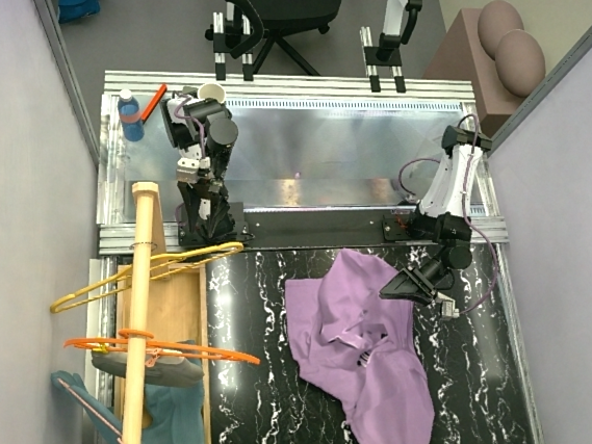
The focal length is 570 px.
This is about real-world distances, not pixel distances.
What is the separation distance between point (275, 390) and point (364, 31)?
127.8 centimetres

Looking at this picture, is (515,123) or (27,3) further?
(515,123)

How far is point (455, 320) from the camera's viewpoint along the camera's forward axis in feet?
5.45

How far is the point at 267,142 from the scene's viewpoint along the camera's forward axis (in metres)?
1.79

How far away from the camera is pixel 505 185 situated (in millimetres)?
1821

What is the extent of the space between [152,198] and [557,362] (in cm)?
119.2

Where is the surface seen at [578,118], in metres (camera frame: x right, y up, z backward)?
(0.733, 0.270, -1.463)

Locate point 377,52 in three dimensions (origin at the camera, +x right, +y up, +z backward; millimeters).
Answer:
(281, 587, -1968)

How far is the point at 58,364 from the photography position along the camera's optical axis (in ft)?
3.94

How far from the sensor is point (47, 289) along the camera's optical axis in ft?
3.70

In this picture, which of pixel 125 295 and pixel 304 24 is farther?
pixel 304 24

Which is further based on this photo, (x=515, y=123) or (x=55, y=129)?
(x=515, y=123)

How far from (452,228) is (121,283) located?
0.86 metres

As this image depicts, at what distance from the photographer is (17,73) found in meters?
0.98

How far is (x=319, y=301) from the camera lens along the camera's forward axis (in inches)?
63.13

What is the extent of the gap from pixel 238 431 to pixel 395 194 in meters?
0.85

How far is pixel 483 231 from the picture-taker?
5.874 feet
